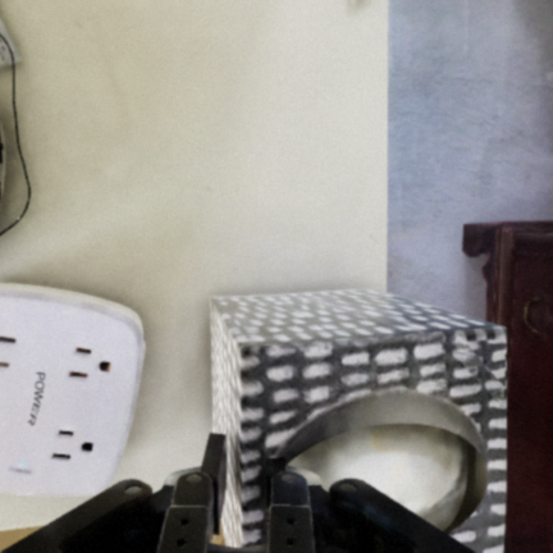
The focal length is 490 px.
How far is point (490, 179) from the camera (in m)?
1.112
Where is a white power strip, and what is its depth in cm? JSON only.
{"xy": [10, 370], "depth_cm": 25.4}
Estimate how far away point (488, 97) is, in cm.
108.6
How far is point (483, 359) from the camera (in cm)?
19.8
